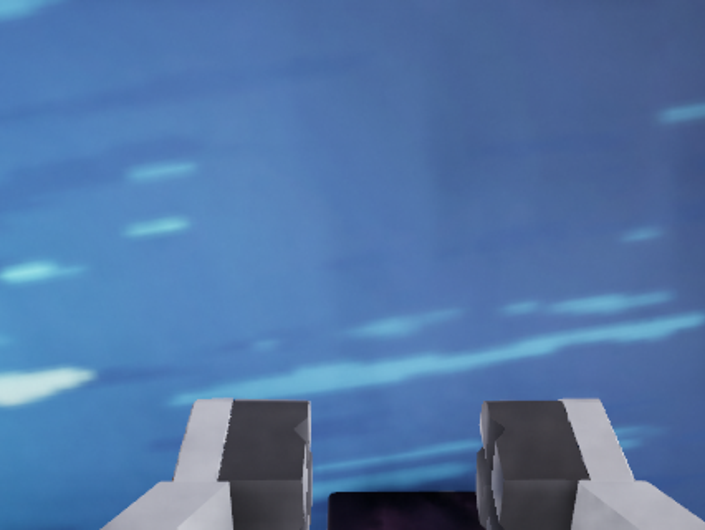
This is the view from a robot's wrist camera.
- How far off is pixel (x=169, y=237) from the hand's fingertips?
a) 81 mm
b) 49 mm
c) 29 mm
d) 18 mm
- b
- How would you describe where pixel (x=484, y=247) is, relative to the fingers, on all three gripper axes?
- right by 15 mm, up by 12 mm, forward by 31 mm
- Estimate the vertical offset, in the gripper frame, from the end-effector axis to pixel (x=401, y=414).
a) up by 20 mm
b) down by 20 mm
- b
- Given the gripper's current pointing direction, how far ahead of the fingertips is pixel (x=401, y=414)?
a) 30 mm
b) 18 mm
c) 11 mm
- a
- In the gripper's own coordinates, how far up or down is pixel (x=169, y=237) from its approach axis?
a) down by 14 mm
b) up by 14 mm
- b
